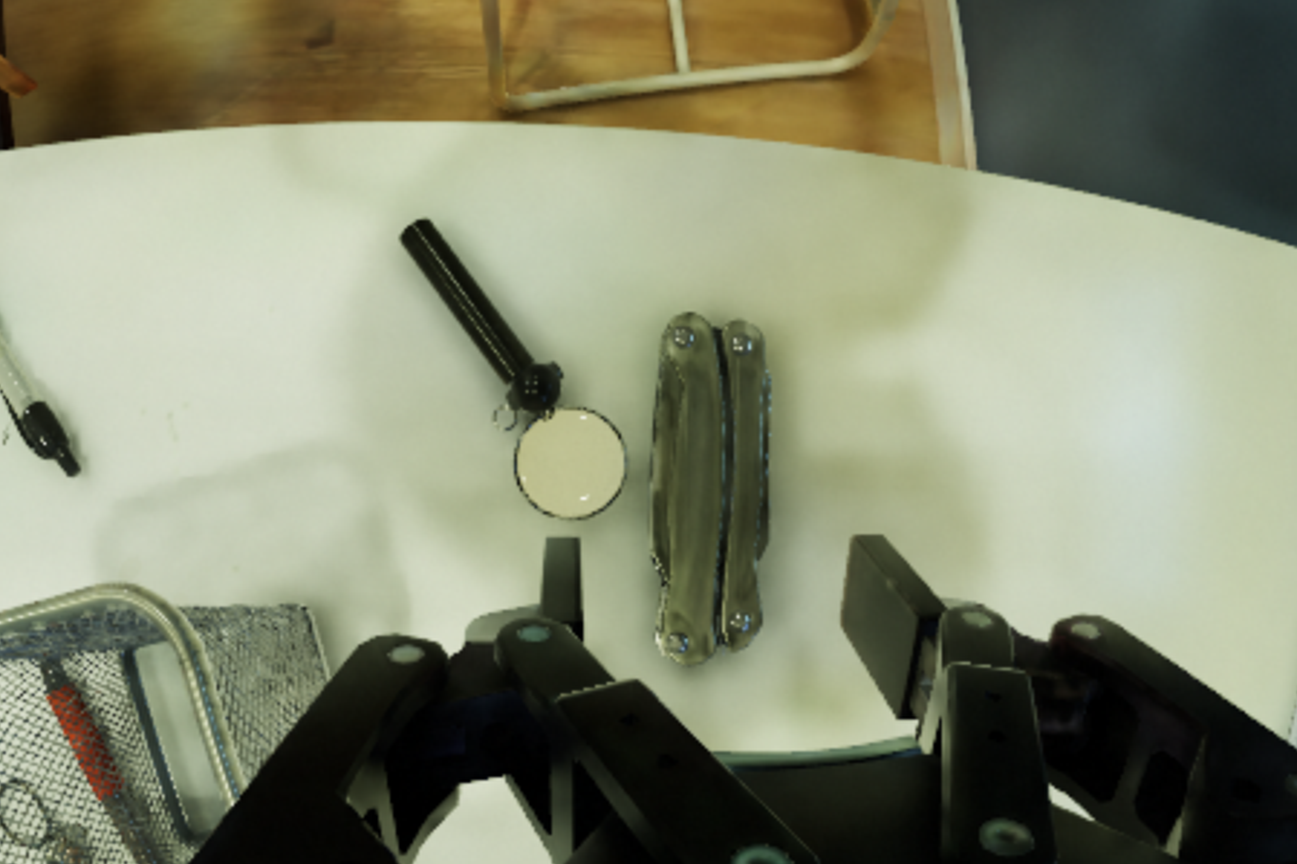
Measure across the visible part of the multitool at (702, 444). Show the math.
Physical size ≈ 10.3 cm
Opposite edges: (695, 312), (717, 678)
Size in pixels = √((717 − 695)² + (678 − 312)²) = 367 px
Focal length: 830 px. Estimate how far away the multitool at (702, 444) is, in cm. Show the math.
Depth = focal length × physical size ÷ size in pixels = 830 × 10.3 ÷ 367 = 23.3 cm
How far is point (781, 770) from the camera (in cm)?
9.6
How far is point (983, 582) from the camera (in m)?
0.251
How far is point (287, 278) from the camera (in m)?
0.242
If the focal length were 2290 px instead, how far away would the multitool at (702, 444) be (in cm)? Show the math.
Depth = focal length × physical size ÷ size in pixels = 2290 × 10.3 ÷ 367 = 64.3 cm
